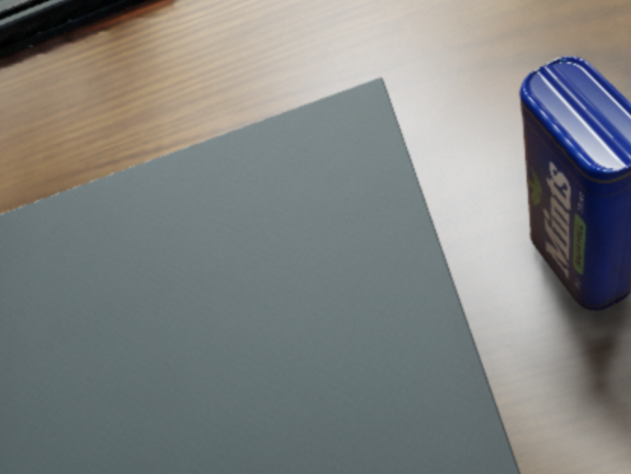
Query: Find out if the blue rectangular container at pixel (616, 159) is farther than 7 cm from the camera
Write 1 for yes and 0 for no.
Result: 1
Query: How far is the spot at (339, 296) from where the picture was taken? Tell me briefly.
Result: 17.0 cm.
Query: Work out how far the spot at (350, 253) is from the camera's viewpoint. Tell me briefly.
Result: 17.6 cm from the camera.
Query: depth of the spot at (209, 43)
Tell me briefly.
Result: About 36.9 cm.
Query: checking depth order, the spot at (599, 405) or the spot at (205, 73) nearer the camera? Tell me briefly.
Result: Looks like the spot at (599, 405).
